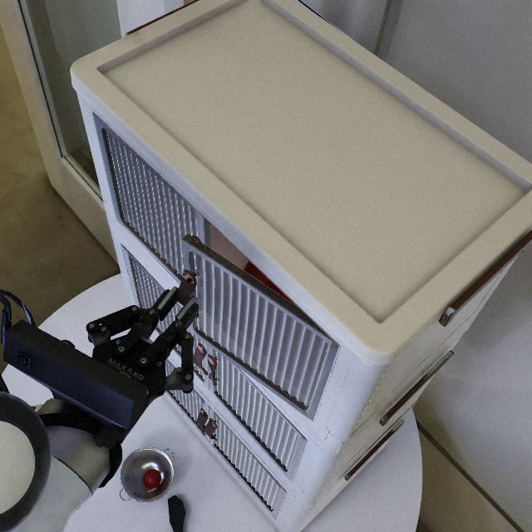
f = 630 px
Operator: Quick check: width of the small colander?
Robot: 0.10 m.
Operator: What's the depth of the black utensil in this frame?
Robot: 1.21 m.
